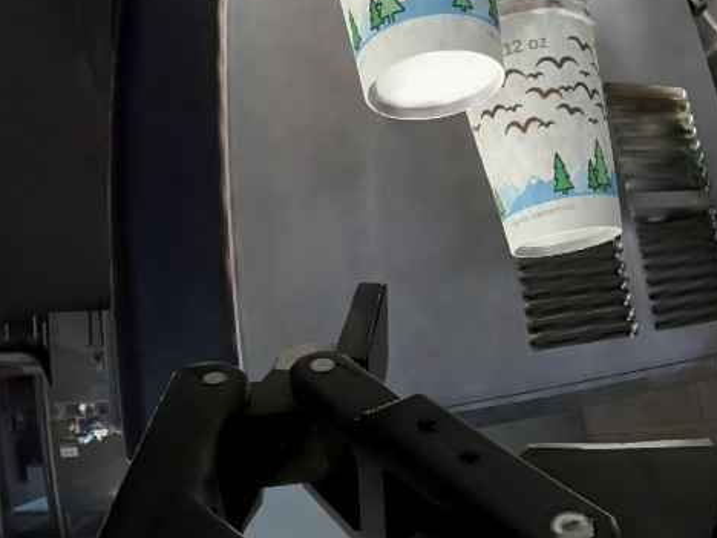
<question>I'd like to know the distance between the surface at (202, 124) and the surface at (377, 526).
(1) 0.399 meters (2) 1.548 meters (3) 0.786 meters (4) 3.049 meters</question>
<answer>(1) 0.399 meters</answer>
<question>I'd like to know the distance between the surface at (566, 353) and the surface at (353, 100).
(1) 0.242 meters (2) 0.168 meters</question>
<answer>(1) 0.242 meters</answer>
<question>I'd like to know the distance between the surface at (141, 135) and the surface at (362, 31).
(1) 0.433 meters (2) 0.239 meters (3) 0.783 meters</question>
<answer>(2) 0.239 meters</answer>
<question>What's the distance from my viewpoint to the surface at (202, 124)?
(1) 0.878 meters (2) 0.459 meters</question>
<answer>(2) 0.459 meters</answer>
